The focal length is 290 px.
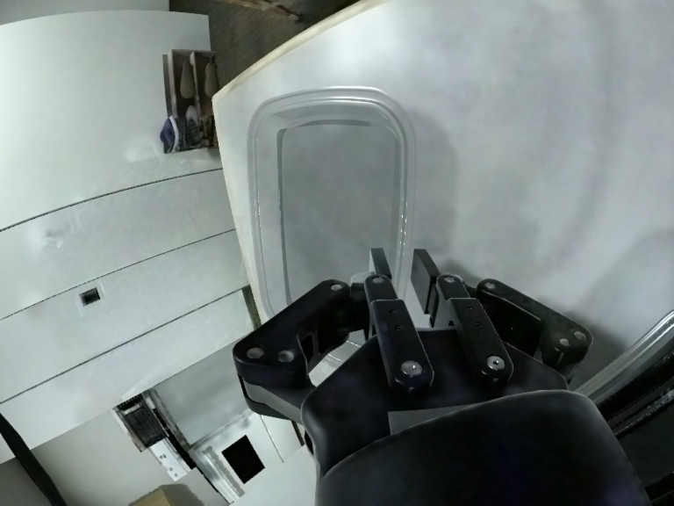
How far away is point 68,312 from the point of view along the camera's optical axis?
0.971 m

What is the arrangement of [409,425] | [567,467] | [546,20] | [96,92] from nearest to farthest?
[567,467], [409,425], [546,20], [96,92]

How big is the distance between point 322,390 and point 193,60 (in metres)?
1.885

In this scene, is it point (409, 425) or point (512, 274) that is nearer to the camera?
point (409, 425)

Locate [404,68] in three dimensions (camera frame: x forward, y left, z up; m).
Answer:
(0.151, -0.041, 0.112)

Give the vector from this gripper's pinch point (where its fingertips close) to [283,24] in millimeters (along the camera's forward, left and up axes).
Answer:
(880, 283, 1057)

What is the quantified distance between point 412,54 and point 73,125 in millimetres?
1613

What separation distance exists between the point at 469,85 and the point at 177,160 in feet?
5.369

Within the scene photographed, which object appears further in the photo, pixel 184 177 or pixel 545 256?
pixel 184 177

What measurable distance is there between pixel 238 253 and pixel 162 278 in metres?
0.506

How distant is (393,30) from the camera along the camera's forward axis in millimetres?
144

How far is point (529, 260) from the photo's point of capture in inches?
5.57

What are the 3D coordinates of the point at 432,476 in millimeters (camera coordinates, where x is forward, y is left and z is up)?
(32, -14, -32)

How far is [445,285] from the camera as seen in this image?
121 millimetres

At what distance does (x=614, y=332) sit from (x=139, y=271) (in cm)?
165.6

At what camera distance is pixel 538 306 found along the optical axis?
10.1cm

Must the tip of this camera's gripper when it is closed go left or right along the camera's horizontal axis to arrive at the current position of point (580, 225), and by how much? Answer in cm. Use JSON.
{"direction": "right", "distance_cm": 9.2}

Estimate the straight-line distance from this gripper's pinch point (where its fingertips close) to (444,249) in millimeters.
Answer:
33

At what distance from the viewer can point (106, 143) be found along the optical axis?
1078 mm

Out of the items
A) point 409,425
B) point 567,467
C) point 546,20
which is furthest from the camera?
point 546,20

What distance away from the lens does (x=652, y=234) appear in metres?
0.088

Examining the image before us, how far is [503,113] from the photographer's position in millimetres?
126

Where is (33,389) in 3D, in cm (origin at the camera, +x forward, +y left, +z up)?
(76.9, 148.7, -66.9)

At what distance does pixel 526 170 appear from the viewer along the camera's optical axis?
12.9 cm

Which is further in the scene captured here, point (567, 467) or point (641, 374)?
point (641, 374)

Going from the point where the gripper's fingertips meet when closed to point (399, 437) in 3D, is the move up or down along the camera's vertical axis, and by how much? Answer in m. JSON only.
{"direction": "down", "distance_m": 0.024}
